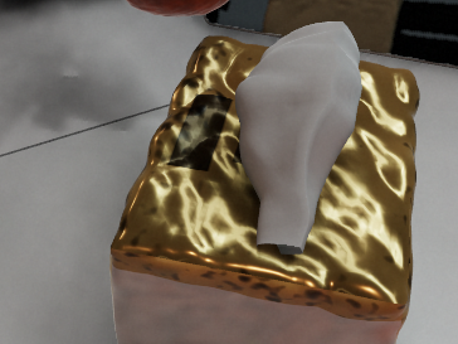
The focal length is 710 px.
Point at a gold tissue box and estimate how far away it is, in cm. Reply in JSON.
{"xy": [297, 246], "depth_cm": 21.9}
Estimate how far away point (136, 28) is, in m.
0.43
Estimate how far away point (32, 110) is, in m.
0.37
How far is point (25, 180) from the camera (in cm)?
32.9
